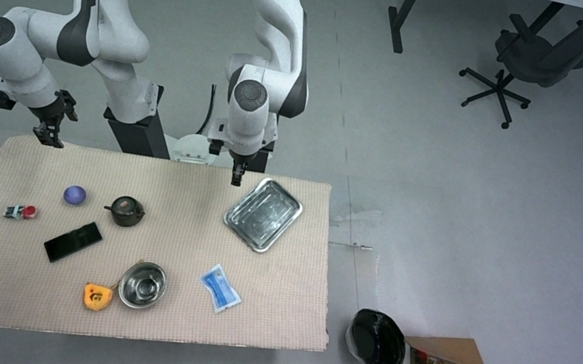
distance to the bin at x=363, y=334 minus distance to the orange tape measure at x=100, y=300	0.8 meters
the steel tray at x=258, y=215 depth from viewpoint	1.2 meters
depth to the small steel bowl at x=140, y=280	1.1 meters
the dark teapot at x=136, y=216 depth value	1.1 meters
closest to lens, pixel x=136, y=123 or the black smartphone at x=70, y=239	the black smartphone at x=70, y=239
